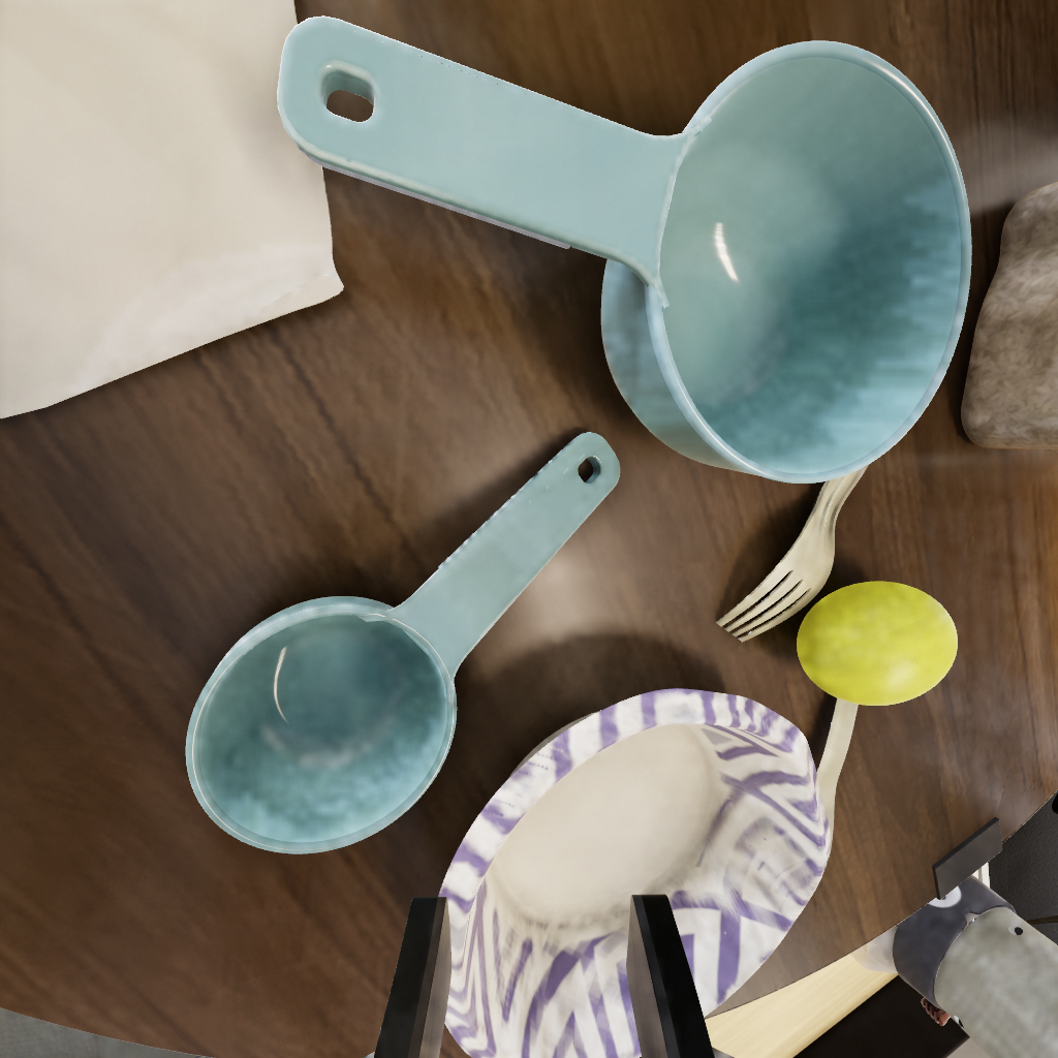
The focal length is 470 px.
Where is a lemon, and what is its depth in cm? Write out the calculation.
Location: (874, 664)
Endpoints: (877, 581), (877, 705)
Span in the image = 705 - 581 = 124 px
Actual span: about 4.5 cm
Depth = focal length * actual span / span in the image = 470 * 4.5 / 124 = 17.1 cm
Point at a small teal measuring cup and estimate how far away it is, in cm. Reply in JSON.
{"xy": [274, 734], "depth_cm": 13.6}
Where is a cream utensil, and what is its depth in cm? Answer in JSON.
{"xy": [815, 549], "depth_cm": 17.6}
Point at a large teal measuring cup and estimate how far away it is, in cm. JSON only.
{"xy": [839, 339], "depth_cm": 14.8}
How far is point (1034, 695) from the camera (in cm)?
26.4
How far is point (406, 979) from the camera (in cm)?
7.9
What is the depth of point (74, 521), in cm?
12.0
